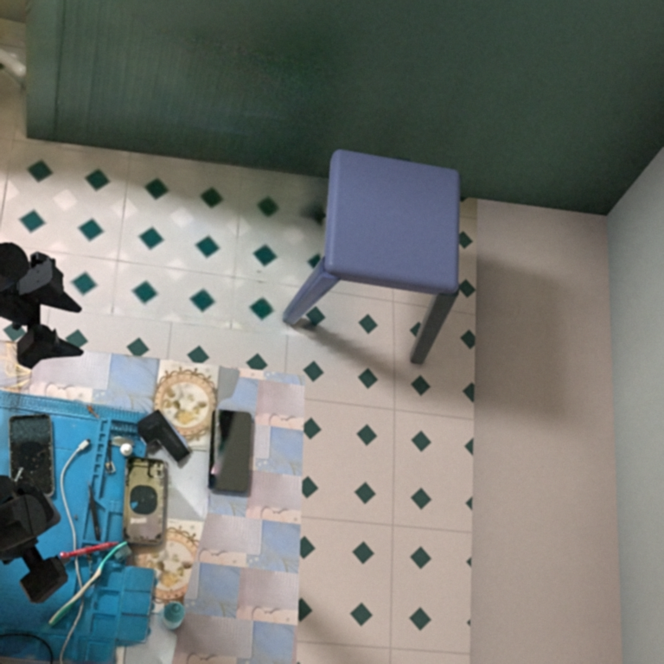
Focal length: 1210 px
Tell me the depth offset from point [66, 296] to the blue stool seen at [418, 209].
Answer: ~3.3 feet
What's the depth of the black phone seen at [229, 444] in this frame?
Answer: ~7.1 feet
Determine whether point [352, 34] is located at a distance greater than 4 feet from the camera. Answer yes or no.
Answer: yes
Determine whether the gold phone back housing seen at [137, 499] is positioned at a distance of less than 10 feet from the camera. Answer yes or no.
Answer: yes
